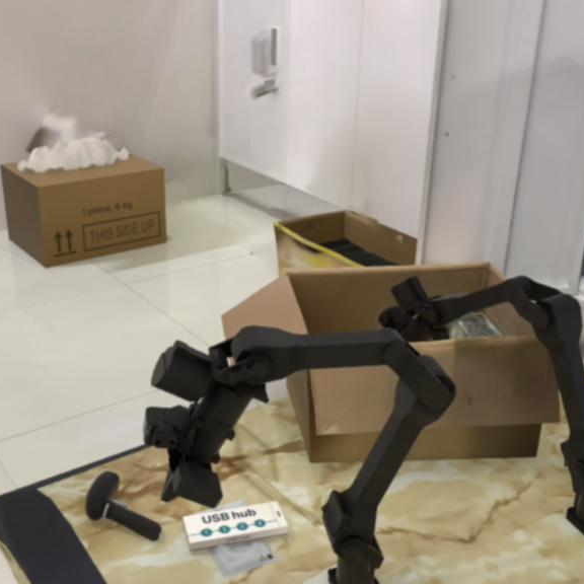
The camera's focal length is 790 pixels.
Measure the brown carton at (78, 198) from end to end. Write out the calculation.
True size ~ 53.8 cm
Endpoints: (6, 214), (164, 181)
Size in pixels = sqrt((164 - 6)**2 + (214 - 181)**2) = 161 px
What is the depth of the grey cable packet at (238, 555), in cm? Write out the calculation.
True size ~ 9.3 cm
Endpoints: (215, 563), (268, 546)
Size in pixels = sqrt((268 - 215)**2 + (563 - 546)**2) = 56 px
Depth = focal length * true size / size in pixels = 790 * 9.3 / 56 = 131.2 cm
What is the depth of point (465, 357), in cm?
143.2
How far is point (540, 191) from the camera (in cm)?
180.9
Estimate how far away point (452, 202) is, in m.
1.847
